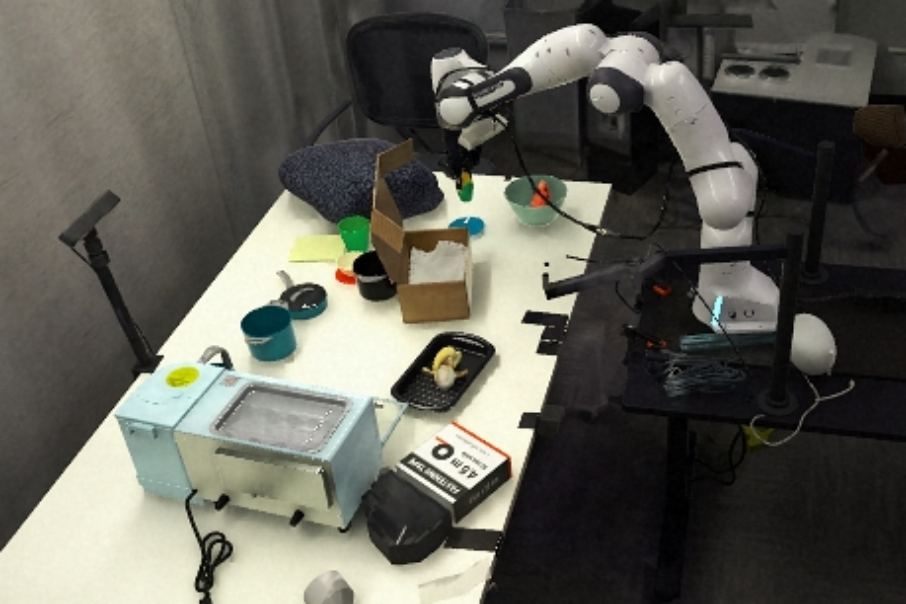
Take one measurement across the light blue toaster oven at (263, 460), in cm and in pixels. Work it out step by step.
Actual span ≈ 47.3 cm
Edge pixels: (174, 499), (402, 402)
Span in pixels = √((402 − 174)² + (499 − 402)²) = 248 px
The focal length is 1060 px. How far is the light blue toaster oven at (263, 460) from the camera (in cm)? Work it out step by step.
Depth = focal length × actual span / span in pixels = 1060 × 47.3 / 248 = 202.2 cm
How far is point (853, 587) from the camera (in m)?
2.779
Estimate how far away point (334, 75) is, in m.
3.985
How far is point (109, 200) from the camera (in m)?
2.212
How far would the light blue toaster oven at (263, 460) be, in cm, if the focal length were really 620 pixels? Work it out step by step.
Depth = focal length × actual span / span in pixels = 620 × 47.3 / 248 = 118.2 cm
